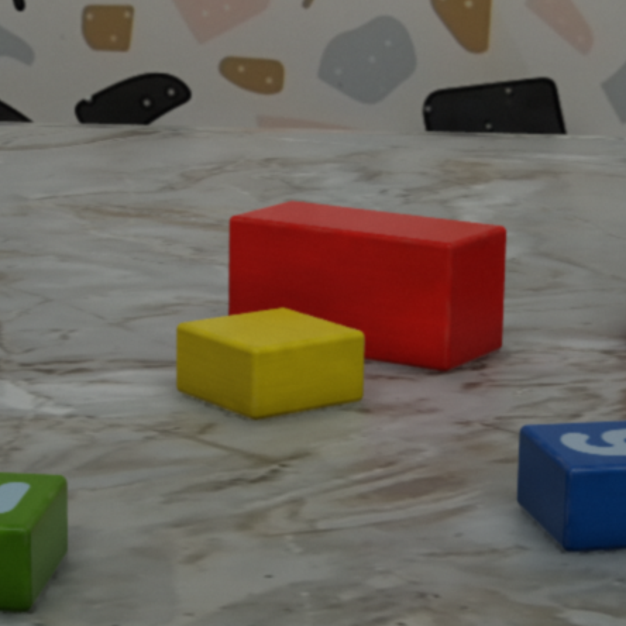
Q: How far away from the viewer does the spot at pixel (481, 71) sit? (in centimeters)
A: 89.0 centimeters, roughly.
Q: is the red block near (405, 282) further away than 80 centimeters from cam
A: No.
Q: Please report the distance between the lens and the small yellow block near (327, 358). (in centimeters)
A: The camera is 45.3 centimeters from the small yellow block near (327, 358).
